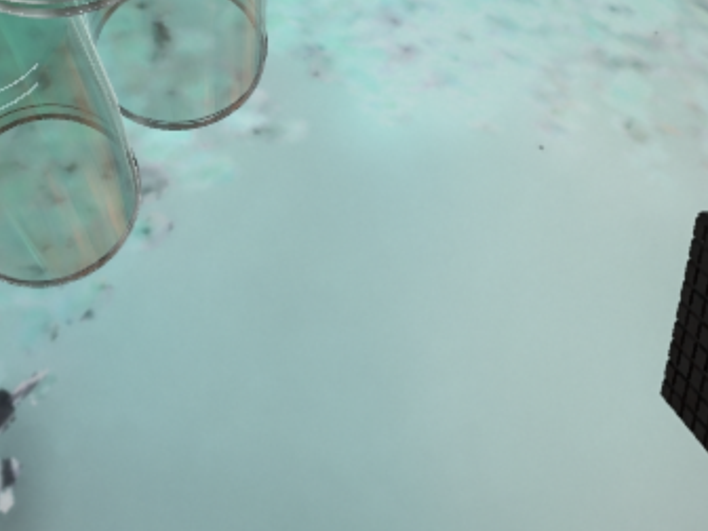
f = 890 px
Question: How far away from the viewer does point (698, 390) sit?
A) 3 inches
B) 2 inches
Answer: A

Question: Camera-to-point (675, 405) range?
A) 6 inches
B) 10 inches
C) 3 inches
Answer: C

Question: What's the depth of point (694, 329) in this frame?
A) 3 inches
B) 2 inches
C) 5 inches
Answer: A

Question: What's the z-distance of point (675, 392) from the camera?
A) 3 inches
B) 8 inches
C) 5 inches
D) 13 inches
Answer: A

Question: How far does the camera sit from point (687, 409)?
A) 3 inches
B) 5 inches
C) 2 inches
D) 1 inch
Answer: A

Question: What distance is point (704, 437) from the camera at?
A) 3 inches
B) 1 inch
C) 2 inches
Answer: A

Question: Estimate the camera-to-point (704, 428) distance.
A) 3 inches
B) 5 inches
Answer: A

